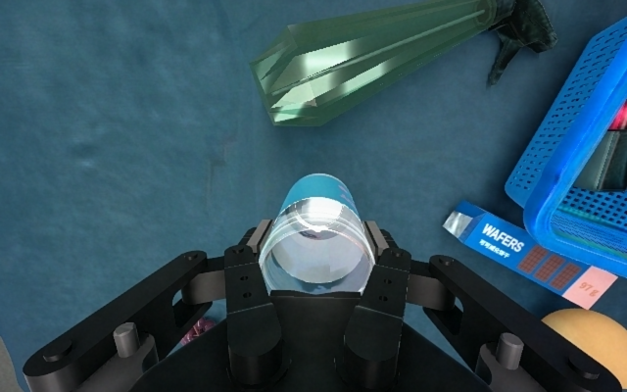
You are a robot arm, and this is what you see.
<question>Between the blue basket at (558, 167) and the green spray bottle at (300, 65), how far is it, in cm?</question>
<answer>24.7 cm.</answer>
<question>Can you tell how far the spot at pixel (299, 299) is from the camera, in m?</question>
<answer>0.082 m.</answer>
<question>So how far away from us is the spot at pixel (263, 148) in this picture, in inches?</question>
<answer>12.7 in.</answer>
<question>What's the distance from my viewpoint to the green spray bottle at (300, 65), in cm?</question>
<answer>22.5 cm.</answer>
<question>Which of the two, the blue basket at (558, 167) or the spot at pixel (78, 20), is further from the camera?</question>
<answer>The spot at pixel (78, 20).</answer>
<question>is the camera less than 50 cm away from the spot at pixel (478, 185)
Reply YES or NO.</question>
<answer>YES.</answer>
